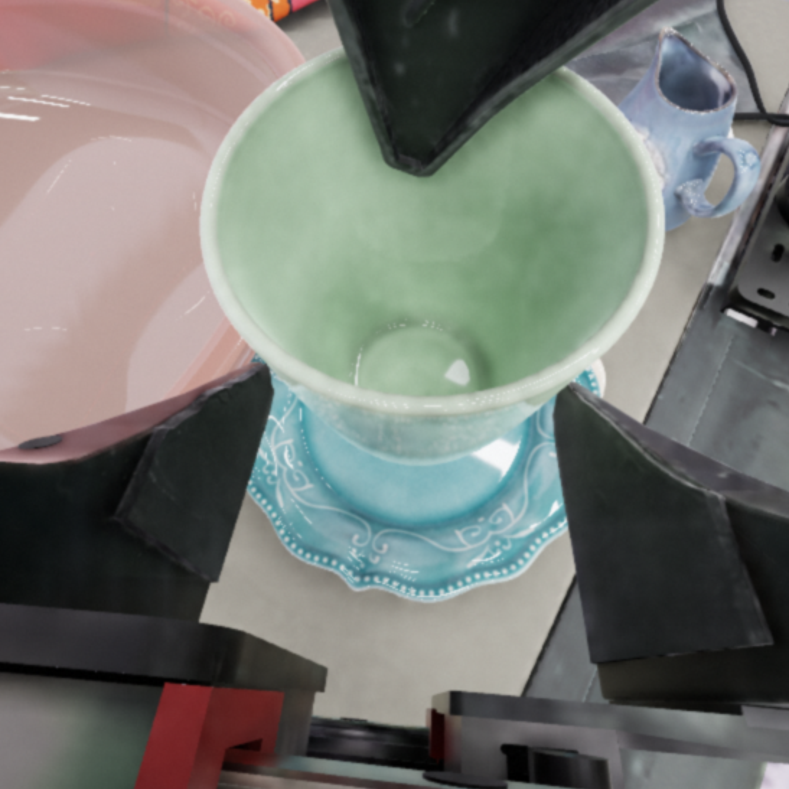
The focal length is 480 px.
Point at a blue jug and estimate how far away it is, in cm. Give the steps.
Pixel: (671, 114)
Edge pixels: (657, 45), (722, 214)
Size in pixels = √((722 − 657)² + (214 − 45)²) = 181 px
Actual size ≈ 11.7 cm
Depth = focal length × actual size / size in pixels = 480 × 11.7 / 181 = 31.0 cm
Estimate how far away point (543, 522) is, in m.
0.248
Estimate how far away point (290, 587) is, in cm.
28.7
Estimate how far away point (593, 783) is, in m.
0.055
